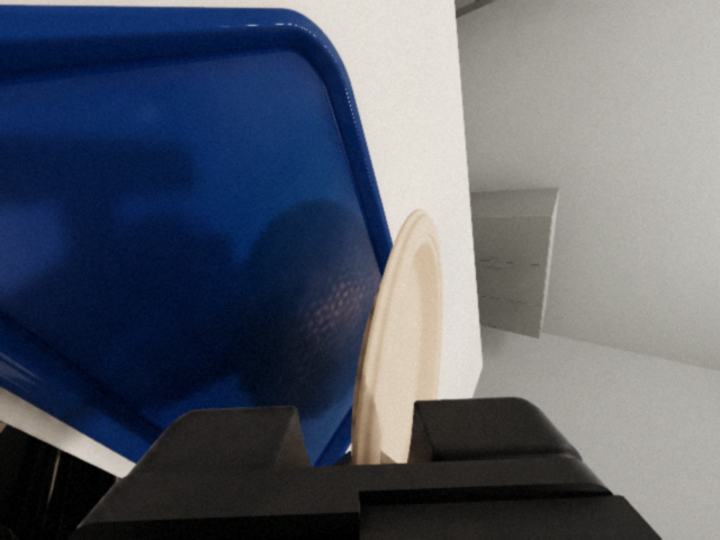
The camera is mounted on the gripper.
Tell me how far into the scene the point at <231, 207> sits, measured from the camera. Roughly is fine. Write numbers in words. eight inches
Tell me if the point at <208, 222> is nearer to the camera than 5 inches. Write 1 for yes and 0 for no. 0
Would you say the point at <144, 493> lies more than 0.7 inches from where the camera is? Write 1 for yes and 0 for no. 1
